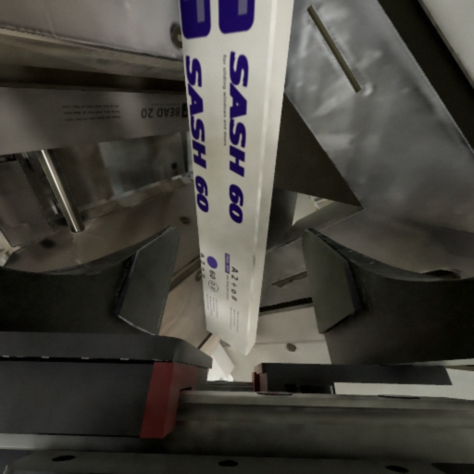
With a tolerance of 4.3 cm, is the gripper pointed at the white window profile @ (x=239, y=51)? nope
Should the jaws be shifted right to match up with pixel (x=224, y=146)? nope
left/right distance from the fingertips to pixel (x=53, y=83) left 16.4 cm
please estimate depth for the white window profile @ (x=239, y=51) 10.8 cm
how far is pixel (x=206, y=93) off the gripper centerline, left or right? left 2.0 cm
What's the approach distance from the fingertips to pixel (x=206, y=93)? 5.5 cm
